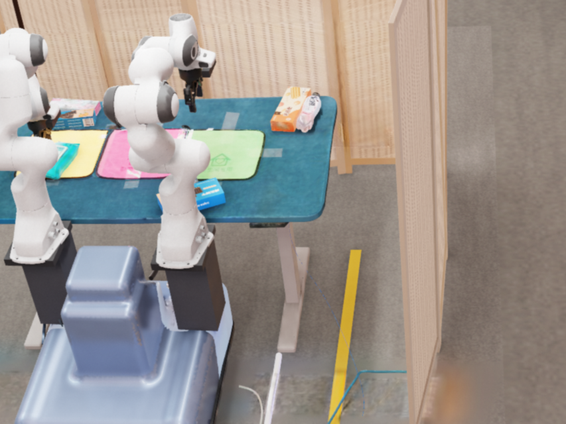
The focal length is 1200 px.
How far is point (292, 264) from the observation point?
454.6cm

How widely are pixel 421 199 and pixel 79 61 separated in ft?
6.919

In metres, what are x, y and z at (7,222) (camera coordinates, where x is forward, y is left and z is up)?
(4.141, 0.953, -0.038)

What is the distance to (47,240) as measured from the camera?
3.916m

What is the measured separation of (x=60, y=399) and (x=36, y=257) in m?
0.476

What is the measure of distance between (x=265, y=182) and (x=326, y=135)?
0.330 metres

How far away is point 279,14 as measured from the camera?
4800 millimetres

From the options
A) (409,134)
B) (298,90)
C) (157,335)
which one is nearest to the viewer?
(409,134)

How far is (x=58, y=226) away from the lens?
156.43 inches

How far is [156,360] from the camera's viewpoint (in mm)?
3999

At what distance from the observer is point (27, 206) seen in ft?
12.698

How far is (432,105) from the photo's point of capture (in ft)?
12.292

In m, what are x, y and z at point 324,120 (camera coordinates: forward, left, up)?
(4.384, -0.151, 0.335)

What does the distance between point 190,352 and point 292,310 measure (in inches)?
28.49

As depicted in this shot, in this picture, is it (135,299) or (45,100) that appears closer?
(135,299)

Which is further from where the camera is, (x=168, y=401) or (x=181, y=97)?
(x=181, y=97)

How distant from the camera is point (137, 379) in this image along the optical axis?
394.1 centimetres
